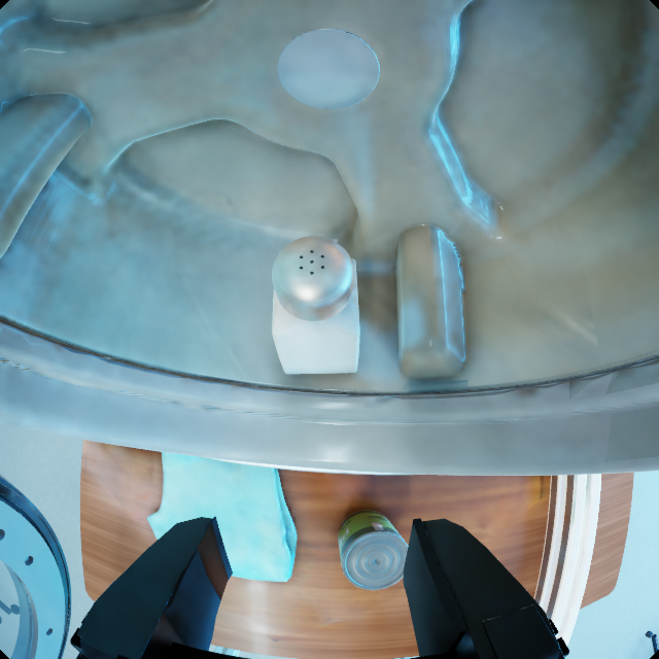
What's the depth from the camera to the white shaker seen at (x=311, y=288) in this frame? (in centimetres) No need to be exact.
approximately 8 cm
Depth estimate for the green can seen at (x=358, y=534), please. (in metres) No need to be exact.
approximately 0.17 m
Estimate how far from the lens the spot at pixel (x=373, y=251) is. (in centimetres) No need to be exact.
approximately 16 cm
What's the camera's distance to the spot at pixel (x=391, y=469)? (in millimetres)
approximately 151 mm
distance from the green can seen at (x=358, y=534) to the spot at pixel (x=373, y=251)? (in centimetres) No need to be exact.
approximately 17 cm
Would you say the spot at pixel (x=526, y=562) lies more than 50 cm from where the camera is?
no
